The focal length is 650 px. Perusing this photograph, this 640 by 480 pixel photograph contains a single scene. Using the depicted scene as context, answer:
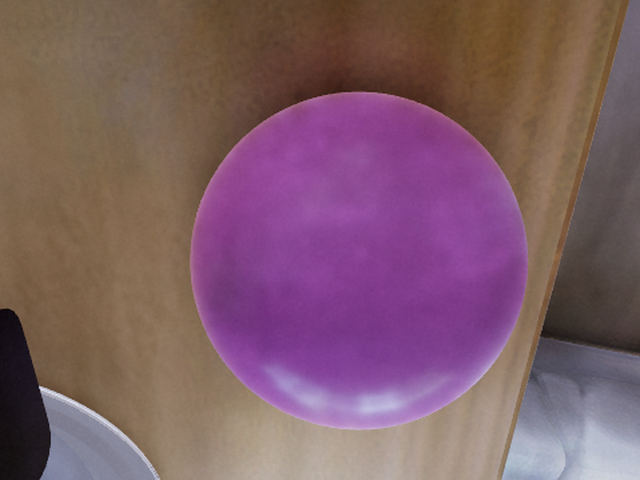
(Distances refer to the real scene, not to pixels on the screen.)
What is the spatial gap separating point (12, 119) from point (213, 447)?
8.6 centimetres

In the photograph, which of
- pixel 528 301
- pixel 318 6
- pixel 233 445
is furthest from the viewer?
pixel 233 445

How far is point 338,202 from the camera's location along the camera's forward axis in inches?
2.94

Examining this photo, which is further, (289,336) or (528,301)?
(528,301)

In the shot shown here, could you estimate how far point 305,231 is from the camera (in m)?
0.075

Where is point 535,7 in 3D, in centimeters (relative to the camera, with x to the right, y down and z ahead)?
(3.5, -3.7, 10.3)

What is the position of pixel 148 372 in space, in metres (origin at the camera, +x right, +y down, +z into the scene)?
(-0.038, 0.029, 0.144)

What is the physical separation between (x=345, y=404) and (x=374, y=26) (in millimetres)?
61

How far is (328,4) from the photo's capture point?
104 mm

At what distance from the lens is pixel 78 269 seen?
13.2 centimetres

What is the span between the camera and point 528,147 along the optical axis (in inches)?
4.52

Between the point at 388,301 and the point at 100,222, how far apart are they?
7.3 cm

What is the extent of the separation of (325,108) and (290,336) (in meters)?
0.030

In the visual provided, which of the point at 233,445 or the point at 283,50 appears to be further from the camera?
the point at 233,445

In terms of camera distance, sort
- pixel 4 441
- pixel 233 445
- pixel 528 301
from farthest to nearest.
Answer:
pixel 233 445, pixel 528 301, pixel 4 441

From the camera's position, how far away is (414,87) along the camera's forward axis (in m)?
0.110

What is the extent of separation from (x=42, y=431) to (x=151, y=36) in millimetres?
64

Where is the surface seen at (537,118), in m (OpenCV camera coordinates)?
(0.038, -0.021, 0.112)

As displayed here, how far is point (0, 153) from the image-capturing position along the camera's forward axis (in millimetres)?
120

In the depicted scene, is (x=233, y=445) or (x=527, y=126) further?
(x=233, y=445)

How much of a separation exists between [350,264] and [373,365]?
13mm

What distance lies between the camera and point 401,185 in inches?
2.97

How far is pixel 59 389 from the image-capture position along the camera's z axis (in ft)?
0.486
